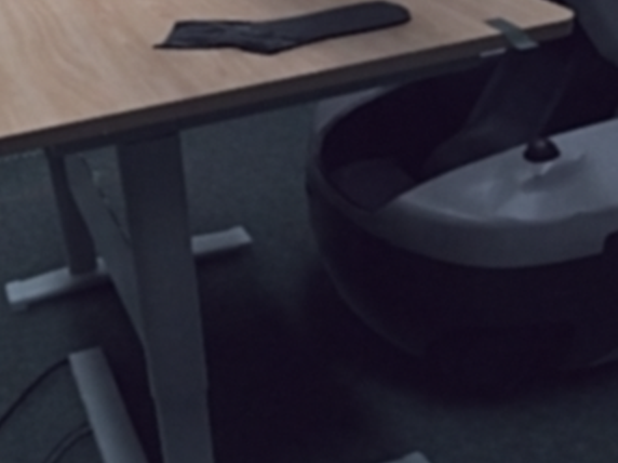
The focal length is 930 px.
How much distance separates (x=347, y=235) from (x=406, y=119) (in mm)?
281

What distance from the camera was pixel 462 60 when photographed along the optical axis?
0.961 m

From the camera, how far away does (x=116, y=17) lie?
1.027 meters

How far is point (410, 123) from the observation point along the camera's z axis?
159.7 cm

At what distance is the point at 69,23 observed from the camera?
1019mm

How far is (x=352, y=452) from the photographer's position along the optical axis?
132.6 cm

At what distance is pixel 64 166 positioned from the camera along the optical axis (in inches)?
61.70

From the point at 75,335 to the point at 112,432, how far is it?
0.314 metres

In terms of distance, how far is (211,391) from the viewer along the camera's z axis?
1.447m

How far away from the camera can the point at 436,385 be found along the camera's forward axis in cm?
145.0

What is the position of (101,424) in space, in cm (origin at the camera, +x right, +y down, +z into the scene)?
(-30.2, 28.1, 133.0)

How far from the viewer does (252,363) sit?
150.6 cm

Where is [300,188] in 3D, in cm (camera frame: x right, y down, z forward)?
(-2.2, -9.3, 203.4)

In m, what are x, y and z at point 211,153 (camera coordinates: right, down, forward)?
(-0.235, -0.187, 2.212)
